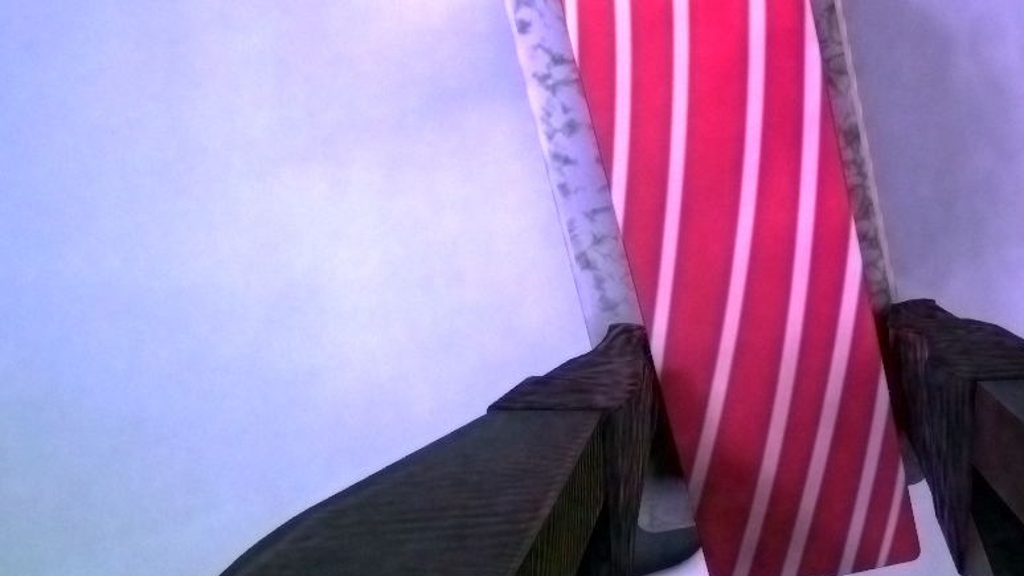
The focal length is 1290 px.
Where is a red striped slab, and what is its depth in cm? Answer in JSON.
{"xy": [757, 205], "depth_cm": 13.6}
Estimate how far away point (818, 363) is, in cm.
13.9
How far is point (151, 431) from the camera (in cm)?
20.9
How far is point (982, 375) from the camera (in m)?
0.12
